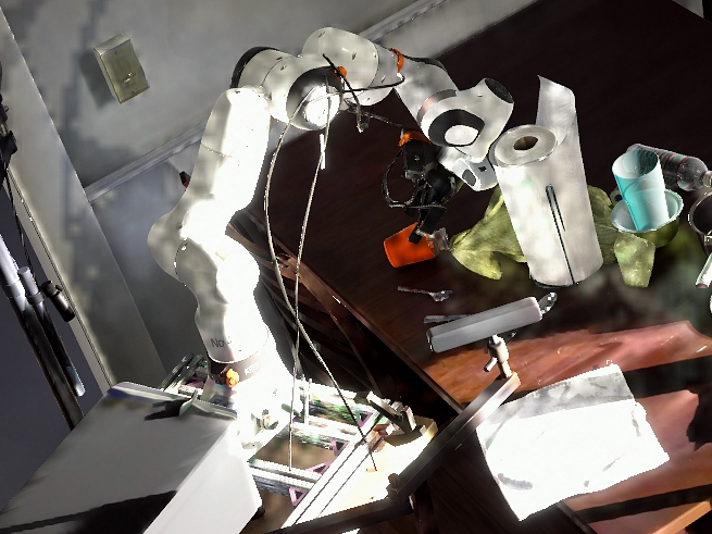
Question: distance camera the white sheet @ (546, 443)
Give it in meters. Roughly is fine.
Answer: approximately 4.2 m

Question: distance camera the paper towel roll @ (524, 203)
Give it in meters. Roughly is fine.
Answer: approximately 4.4 m

Question: distance camera the spot at (632, 395)
Give it in meters. Roughly is fine.
Answer: approximately 4.2 m

